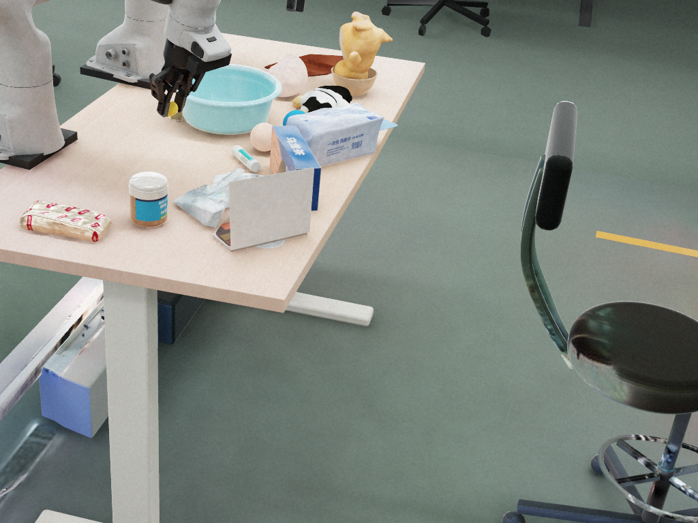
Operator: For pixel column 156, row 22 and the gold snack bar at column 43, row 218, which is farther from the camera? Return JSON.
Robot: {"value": "pixel column 156, row 22"}
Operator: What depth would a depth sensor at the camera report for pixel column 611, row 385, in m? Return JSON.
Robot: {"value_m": 2.0}
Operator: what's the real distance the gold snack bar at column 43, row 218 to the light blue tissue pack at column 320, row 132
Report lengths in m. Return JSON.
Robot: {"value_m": 0.6}
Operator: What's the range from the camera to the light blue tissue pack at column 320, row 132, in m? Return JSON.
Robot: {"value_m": 2.1}
